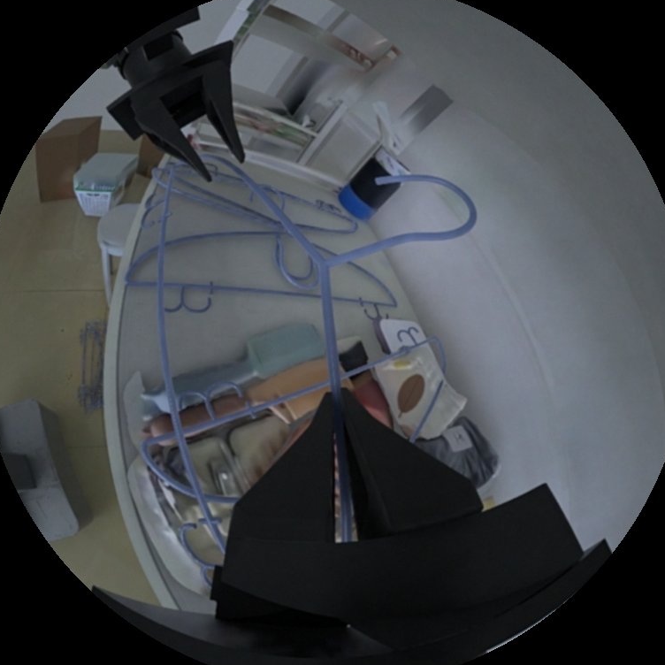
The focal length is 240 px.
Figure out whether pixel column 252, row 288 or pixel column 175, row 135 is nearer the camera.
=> Pixel column 175, row 135
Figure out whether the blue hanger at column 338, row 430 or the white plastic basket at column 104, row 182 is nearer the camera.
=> The blue hanger
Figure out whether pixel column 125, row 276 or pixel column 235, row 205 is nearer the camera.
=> Pixel column 125, row 276
